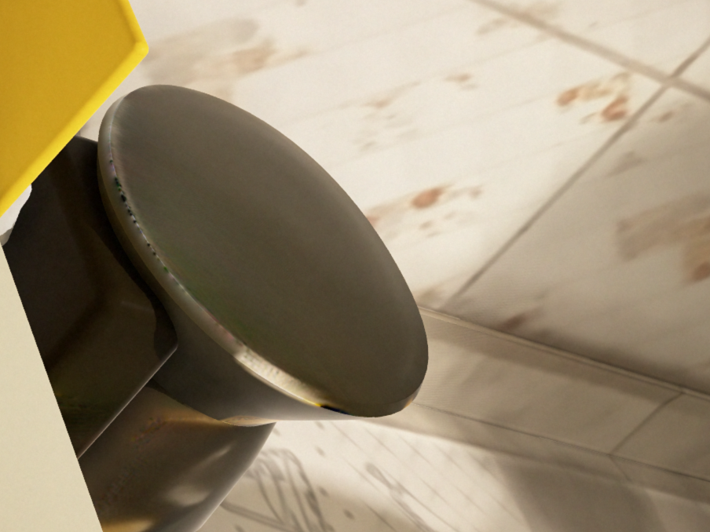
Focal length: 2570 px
Which of the two, the spot at x=20, y=355 or the spot at x=129, y=482, is further from the camera? -> the spot at x=129, y=482
Is the spot at x=166, y=517 more than 200 centimetres from where the picture was taken? -> no
distance camera the spot at x=312, y=373 -> 96.6 centimetres
Distance of the spot at x=288, y=189 from the lens? -> 105.2 centimetres
Quick check: how far is the spot at x=288, y=189 from the spot at x=173, y=459? -> 12.2 centimetres
Tell me the distance from the viewpoint to the spot at x=363, y=340. -> 100.7 centimetres
Could you work out the distance between the spot at x=312, y=373 and the spot at x=20, y=355? -> 20.0 centimetres
